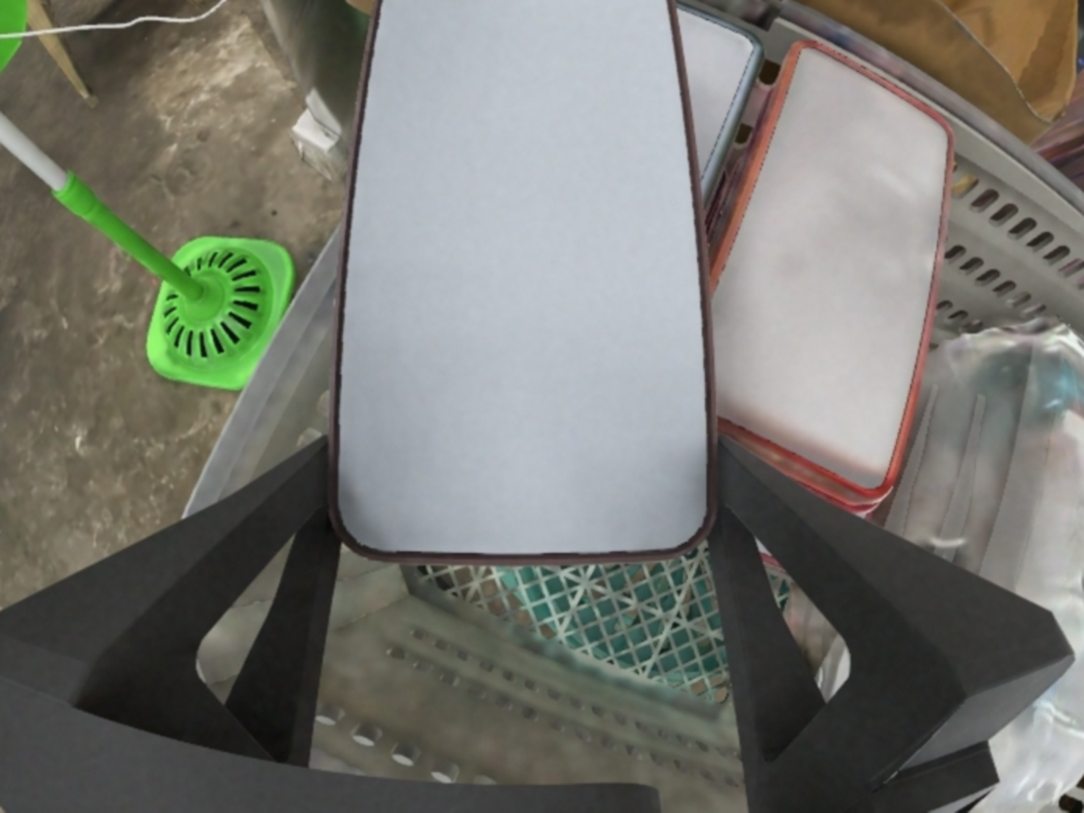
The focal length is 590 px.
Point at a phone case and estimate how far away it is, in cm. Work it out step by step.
Position in the image: (516, 312)
Edges: (338, 246), (706, 246)
Size in pixels = 706 - 338 = 368 px
Actual size ≈ 7.3 cm
Distance = focal length × actual size / size in pixels = 590 × 7.3 / 368 = 11.7 cm
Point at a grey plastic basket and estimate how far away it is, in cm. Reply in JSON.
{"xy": [431, 686], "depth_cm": 22.3}
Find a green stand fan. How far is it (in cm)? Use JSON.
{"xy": [226, 312], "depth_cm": 94.1}
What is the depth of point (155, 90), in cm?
115.9
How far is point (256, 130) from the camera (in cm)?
112.5
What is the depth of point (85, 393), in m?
0.956
